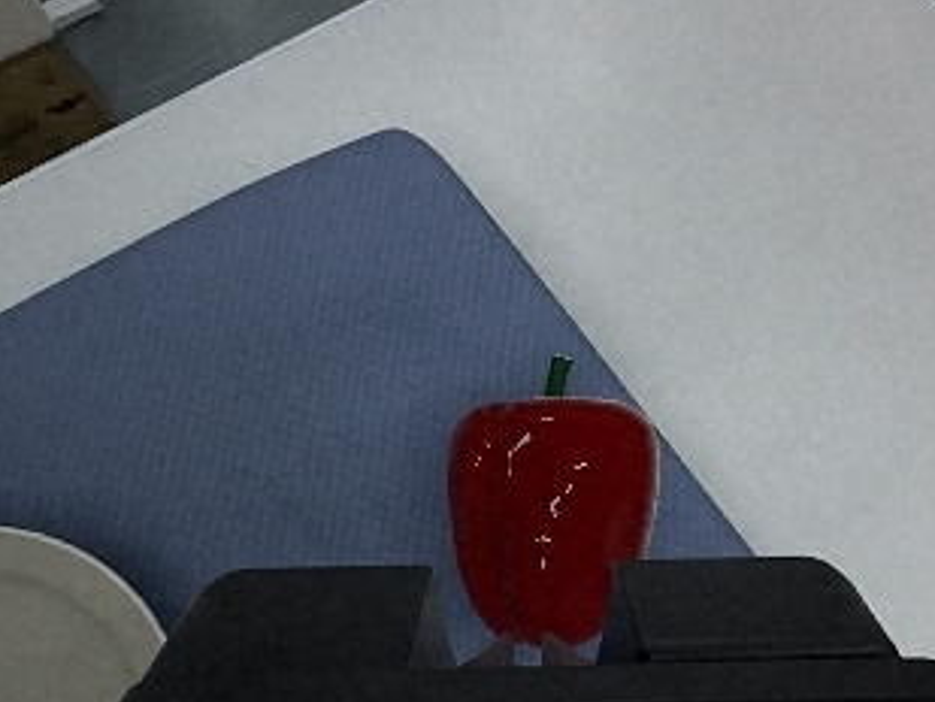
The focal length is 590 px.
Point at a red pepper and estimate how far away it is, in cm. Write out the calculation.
Pixel: (549, 567)
Opposite edges: (448, 502), (655, 502)
Apparent size = 655 - 448 = 207 px
Physical size ≈ 6.9 cm
Distance from the camera = focal length · physical size / apparent size = 590 · 6.9 / 207 = 19.7 cm
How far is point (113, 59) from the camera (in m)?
1.275
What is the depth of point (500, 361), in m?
0.266
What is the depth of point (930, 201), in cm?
34.5
